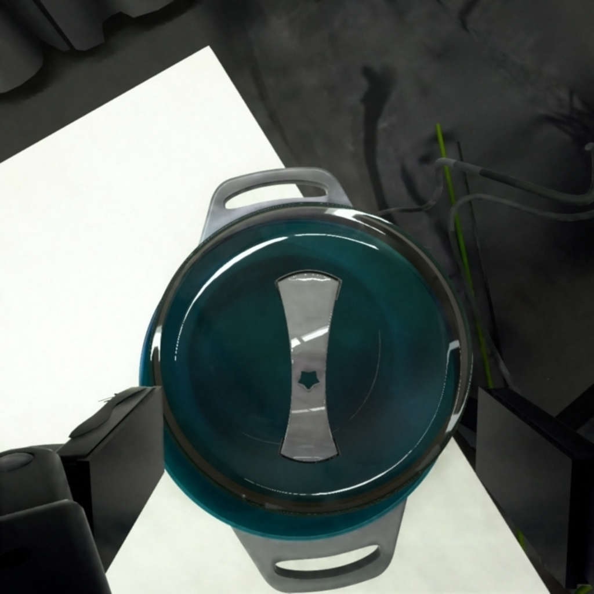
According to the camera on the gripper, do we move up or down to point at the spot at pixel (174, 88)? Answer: up
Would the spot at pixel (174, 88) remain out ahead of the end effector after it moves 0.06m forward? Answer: yep
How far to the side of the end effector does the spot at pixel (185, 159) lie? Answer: 0.06m to the left
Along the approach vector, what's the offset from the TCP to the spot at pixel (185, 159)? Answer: about 0.14m
